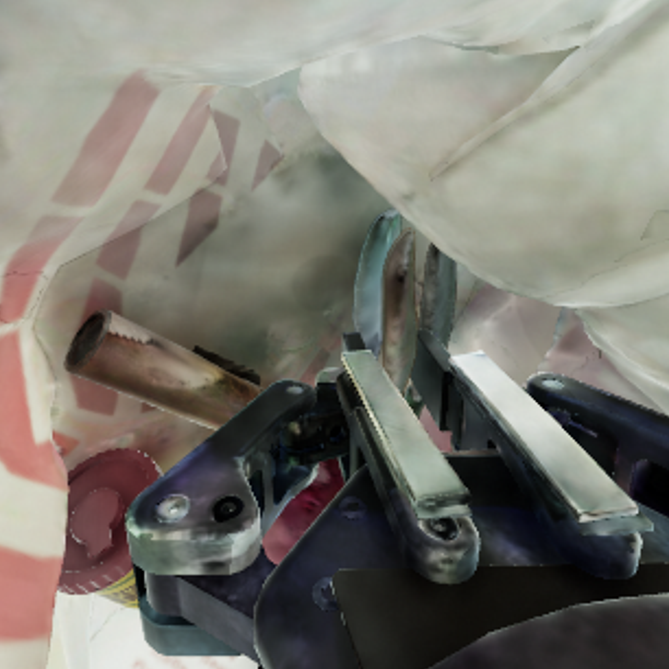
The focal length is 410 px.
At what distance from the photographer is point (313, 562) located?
0.074m

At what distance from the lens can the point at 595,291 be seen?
11.2 cm

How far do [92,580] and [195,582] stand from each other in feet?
0.326

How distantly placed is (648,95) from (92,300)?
163mm

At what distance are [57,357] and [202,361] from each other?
5.3 centimetres

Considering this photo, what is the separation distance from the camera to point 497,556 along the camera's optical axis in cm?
7.7

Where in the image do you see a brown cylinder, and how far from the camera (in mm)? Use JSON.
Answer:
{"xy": [156, 368], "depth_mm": 149}

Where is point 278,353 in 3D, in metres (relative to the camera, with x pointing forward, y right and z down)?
(0.208, -0.030, 0.006)

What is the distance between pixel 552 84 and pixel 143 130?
74 mm

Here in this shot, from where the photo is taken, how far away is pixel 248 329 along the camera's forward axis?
19.1 centimetres

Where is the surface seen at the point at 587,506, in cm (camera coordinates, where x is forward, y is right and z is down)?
(7.3, 3.8, 2.5)

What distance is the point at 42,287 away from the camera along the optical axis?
13.2cm

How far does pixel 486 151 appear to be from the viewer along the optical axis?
0.281 feet

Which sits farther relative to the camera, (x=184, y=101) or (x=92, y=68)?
(x=184, y=101)

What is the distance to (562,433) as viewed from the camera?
0.089 metres

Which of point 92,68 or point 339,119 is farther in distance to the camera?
point 339,119

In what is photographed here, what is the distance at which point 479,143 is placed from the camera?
0.271 feet

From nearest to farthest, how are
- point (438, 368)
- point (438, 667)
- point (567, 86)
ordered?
1. point (438, 667)
2. point (567, 86)
3. point (438, 368)
